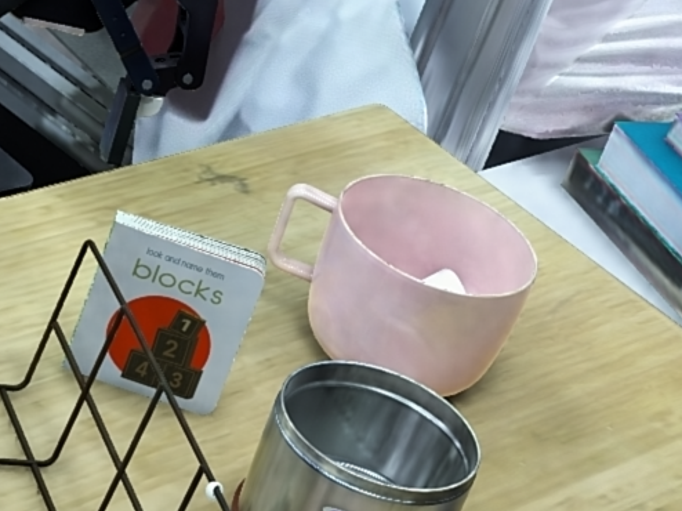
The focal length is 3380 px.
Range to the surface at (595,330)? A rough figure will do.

Approximately 2.2 m.

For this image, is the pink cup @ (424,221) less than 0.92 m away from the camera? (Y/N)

N.

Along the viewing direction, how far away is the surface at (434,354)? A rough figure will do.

Approximately 2.0 m.

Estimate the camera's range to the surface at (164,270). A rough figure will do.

Approximately 1.9 m.

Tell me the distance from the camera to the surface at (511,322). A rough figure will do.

Approximately 2.0 m.

